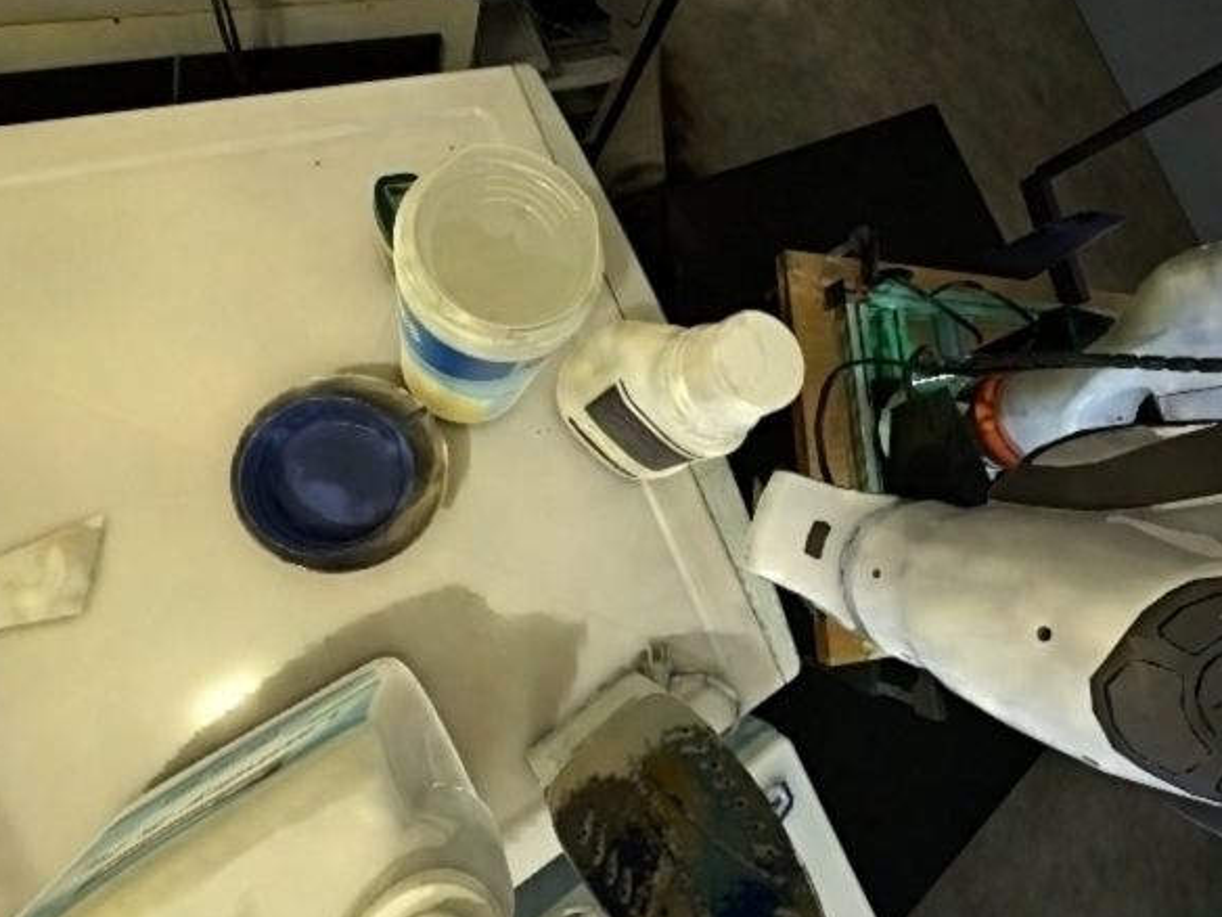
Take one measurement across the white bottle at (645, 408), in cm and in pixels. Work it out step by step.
Physical span ≈ 12.1 cm
Edge pixels: (599, 328), (679, 468)
Span in pixels = √((679 - 599)² + (468 - 328)²) = 161 px
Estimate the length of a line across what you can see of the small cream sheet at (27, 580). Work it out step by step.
Physical span ≈ 4.8 cm
Edge pixels: (16, 550), (42, 619)
Span in pixels = √((42 - 16)² + (619 - 550)²) = 74 px
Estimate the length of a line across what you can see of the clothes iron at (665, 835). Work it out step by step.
Physical span ≈ 11.2 cm
Edge pixels: (586, 887), (754, 779)
Span in pixels = √((754 - 586)² + (887 - 779)²) = 200 px
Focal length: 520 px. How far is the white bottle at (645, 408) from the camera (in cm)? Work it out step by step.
Distance from the camera = focal length · physical span / span in pixels = 520 · 12.1 / 161 = 39.1 cm
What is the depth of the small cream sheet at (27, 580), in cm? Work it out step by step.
Distance from the camera = focal length · physical span / span in pixels = 520 · 4.8 / 74 = 33.7 cm
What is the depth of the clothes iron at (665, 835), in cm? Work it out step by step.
Distance from the camera = focal length · physical span / span in pixels = 520 · 11.2 / 200 = 29.1 cm
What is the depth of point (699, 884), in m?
0.270
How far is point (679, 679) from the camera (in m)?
0.471
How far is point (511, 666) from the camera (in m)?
0.427
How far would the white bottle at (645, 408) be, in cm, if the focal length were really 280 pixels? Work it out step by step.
Distance from the camera = focal length · physical span / span in pixels = 280 · 12.1 / 161 = 21.0 cm
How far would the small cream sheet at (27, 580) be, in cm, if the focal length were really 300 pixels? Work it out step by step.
Distance from the camera = focal length · physical span / span in pixels = 300 · 4.8 / 74 = 19.5 cm
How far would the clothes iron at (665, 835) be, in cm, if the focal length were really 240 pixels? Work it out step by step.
Distance from the camera = focal length · physical span / span in pixels = 240 · 11.2 / 200 = 13.4 cm
